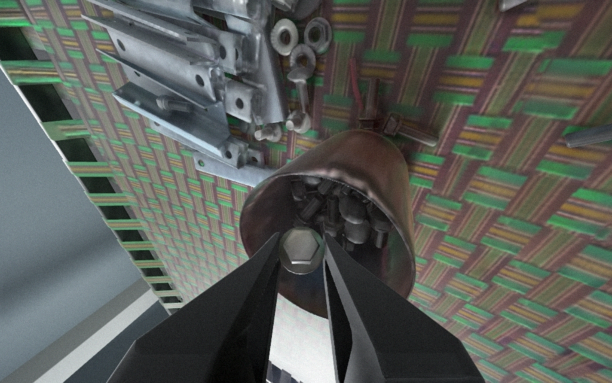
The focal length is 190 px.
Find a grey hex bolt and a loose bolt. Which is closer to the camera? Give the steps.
Grey hex bolt: pixel (296, 252), depth ≈ 9.4 cm
Loose bolt: pixel (275, 135), depth ≈ 23.5 cm
Comparison: 9.4 < 23.5
Answer: grey hex bolt
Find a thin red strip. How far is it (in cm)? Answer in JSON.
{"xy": [354, 65], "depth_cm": 17.6}
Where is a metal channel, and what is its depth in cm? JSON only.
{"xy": [149, 87], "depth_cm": 25.4}
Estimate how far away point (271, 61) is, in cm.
18.5
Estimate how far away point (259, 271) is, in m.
0.07
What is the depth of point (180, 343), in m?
0.04
